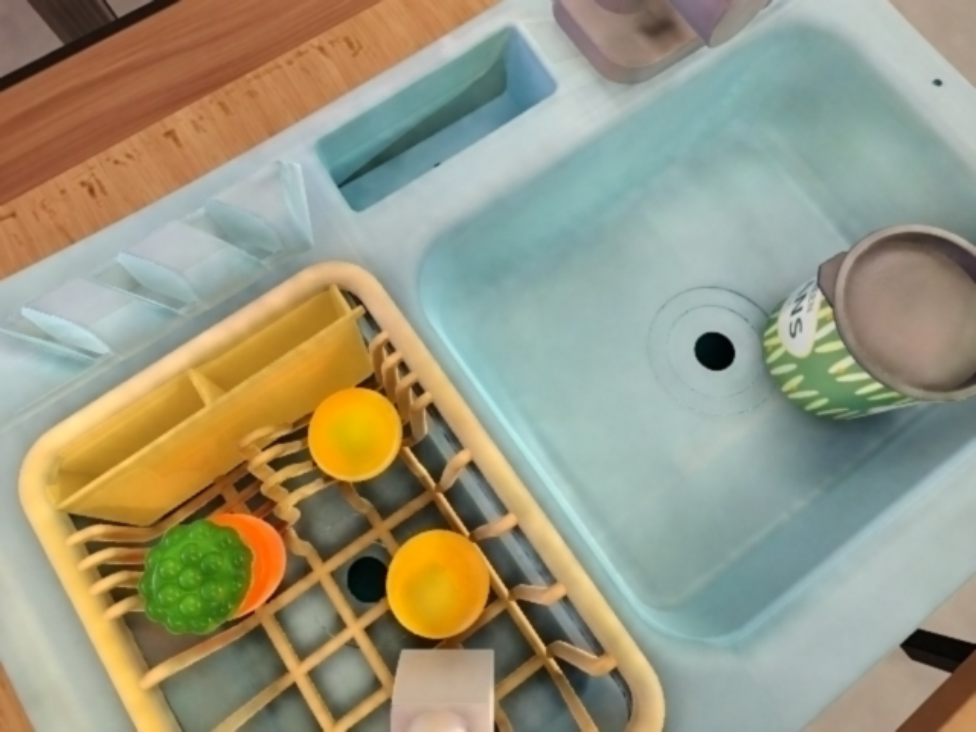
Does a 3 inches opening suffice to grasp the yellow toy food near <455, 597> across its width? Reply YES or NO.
YES

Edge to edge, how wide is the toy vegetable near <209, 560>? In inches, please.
Measured across, the toy vegetable near <209, 560> comes to 1.2 inches.

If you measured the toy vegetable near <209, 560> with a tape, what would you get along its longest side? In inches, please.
The actual length of the toy vegetable near <209, 560> is close to 1.8 inches.

